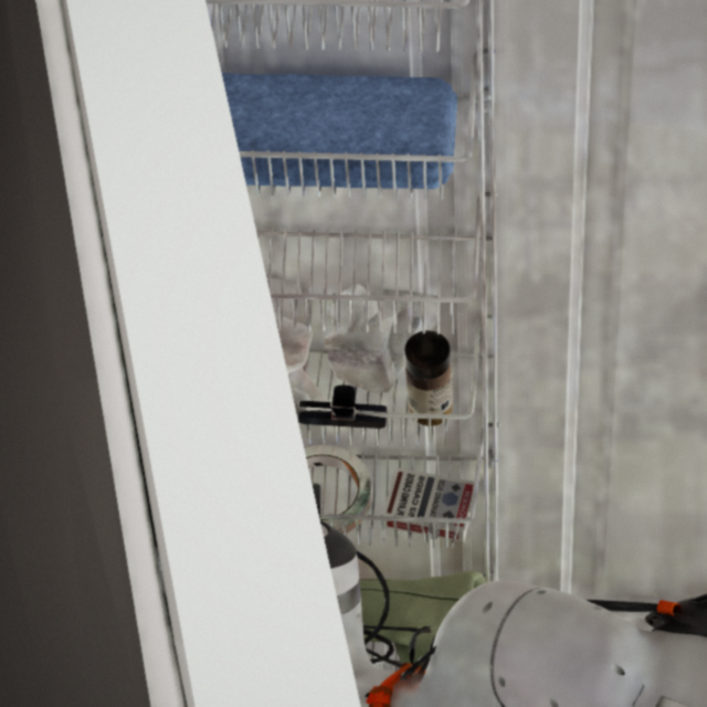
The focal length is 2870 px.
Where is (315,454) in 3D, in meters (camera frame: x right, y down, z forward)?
(-0.040, 0.106, 2.993)

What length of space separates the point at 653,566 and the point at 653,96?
0.82 metres

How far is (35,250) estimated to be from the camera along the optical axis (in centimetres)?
128.0

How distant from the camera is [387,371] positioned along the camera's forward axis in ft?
9.19

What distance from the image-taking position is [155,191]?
4.073 ft

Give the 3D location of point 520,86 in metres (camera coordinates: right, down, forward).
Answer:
(0.146, -0.233, 2.507)

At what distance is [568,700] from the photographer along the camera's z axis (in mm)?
2368

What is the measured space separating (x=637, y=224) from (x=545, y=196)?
0.10 m

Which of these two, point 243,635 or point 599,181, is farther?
point 599,181

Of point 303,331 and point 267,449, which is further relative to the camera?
point 303,331

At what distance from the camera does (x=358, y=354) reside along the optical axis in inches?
109.42

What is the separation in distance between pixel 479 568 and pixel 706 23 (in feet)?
3.10

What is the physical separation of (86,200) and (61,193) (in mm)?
385

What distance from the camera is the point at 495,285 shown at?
9.008 ft

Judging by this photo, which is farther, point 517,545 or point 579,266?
point 517,545

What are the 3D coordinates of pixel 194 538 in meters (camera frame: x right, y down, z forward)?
(-0.063, 0.074, 1.139)

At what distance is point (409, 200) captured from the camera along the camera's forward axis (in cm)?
266.1

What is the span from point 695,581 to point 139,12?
2009mm

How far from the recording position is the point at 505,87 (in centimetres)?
251.0

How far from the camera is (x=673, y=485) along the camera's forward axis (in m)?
3.04

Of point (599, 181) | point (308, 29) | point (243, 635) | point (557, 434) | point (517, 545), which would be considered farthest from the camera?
point (517, 545)

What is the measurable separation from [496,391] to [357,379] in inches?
6.65

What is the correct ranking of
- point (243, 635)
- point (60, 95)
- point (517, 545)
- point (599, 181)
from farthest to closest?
1. point (517, 545)
2. point (599, 181)
3. point (60, 95)
4. point (243, 635)
